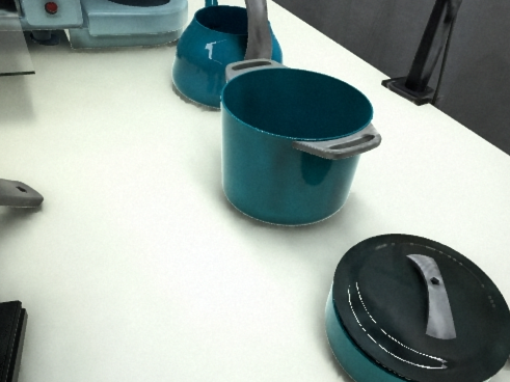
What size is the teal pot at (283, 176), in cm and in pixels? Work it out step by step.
Physical span ~ 10.3 cm
Opposite edges: (221, 128), (358, 165)
Apparent span = sqrt((358 - 221)**2 + (165 - 128)**2) = 142 px
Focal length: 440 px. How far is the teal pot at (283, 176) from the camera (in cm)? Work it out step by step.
Distance from the camera = focal length * physical span / apparent span = 440 * 10.3 / 142 = 31.9 cm
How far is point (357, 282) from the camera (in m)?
0.265
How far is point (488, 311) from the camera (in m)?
0.266
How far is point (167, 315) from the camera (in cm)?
26.9
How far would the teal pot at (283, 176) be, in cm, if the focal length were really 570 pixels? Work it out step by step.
Distance from the camera = focal length * physical span / apparent span = 570 * 10.3 / 142 = 41.3 cm
